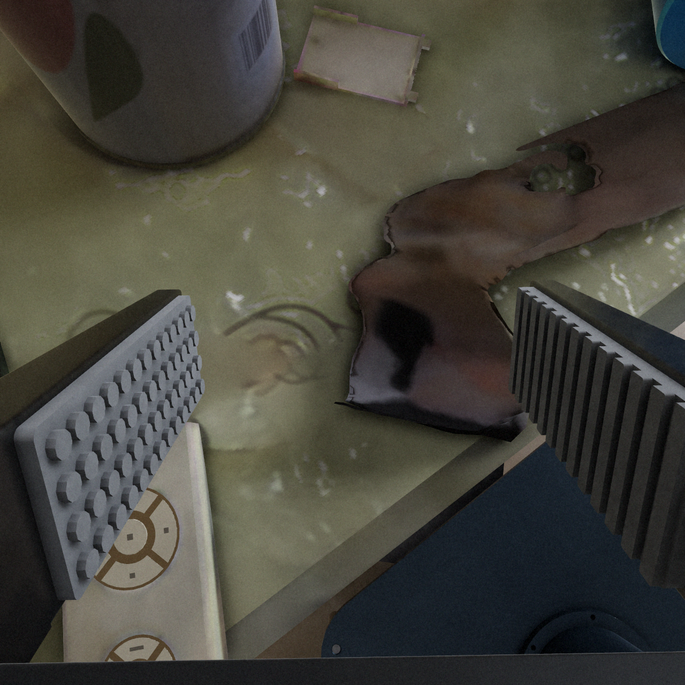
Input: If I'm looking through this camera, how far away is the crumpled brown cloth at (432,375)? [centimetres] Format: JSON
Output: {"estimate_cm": 19.7}
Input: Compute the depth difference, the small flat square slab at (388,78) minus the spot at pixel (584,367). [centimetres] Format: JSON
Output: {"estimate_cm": 15.8}
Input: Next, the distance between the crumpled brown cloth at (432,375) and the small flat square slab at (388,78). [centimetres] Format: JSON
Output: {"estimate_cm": 13.7}
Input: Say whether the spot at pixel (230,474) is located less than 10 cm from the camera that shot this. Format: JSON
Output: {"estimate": false}
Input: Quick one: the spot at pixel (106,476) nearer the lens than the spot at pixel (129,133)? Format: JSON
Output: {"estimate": true}
